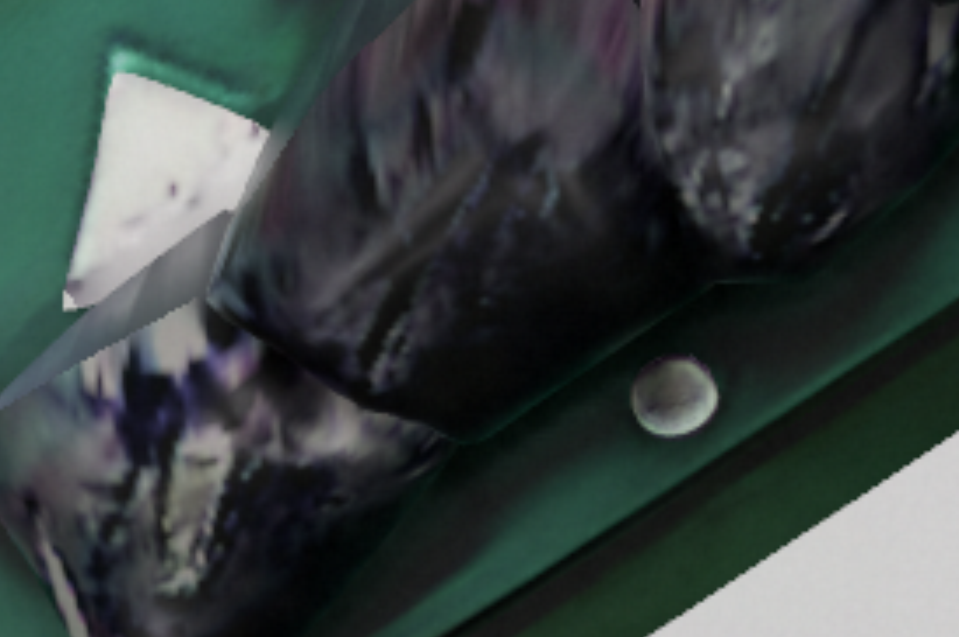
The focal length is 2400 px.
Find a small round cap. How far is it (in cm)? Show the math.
Position in the image: (670, 386)
Edge pixels: (673, 353), (673, 441)
Size in pixels = 441 - 353 = 88 px
Actual size ≈ 3.6 cm
Distance from the camera = focal length · actual size / size in pixels = 2400 · 3.6 / 88 = 98.2 cm
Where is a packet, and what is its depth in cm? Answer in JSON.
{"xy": [470, 260], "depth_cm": 85.6}
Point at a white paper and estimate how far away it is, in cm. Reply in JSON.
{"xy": [138, 194], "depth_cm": 101.3}
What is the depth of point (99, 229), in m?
1.009
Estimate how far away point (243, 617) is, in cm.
85.4
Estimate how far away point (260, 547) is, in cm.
85.1
